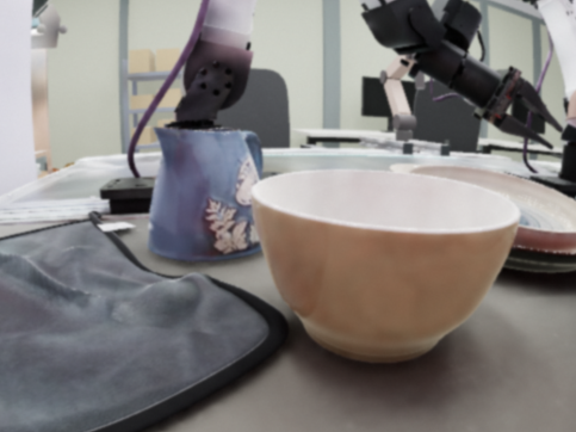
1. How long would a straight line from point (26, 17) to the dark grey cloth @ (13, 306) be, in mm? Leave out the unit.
607
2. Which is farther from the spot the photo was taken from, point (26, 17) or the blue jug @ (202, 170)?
point (26, 17)
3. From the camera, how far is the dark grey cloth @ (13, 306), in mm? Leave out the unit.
164
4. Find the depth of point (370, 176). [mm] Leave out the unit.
217
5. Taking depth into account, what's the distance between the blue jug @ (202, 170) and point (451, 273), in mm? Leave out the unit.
177
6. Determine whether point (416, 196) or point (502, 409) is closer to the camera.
point (502, 409)
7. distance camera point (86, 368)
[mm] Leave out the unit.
125
